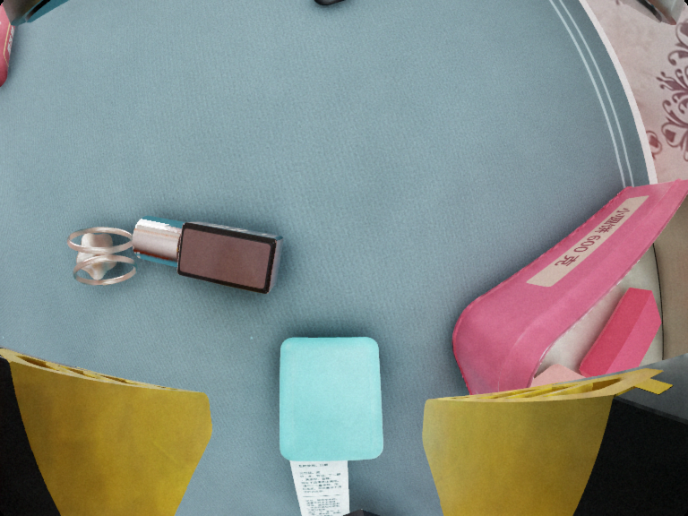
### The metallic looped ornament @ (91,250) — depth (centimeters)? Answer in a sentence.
The range from the camera to the metallic looped ornament @ (91,250) is 8.1 centimeters.

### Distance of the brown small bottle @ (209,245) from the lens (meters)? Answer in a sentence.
Along the camera's viewing axis, the brown small bottle @ (209,245) is 0.095 meters out.

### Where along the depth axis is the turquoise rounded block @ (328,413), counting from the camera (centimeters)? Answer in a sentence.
The distance from the camera to the turquoise rounded block @ (328,413) is 9.8 centimeters.

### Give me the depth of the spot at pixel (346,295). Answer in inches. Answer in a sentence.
From where the picture was taken, the spot at pixel (346,295) is about 4.8 inches away.

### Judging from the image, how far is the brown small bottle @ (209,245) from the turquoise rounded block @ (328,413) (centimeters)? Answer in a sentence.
As the crow flies, the brown small bottle @ (209,245) to the turquoise rounded block @ (328,413) is 7.4 centimeters.

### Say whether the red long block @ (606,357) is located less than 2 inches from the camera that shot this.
no

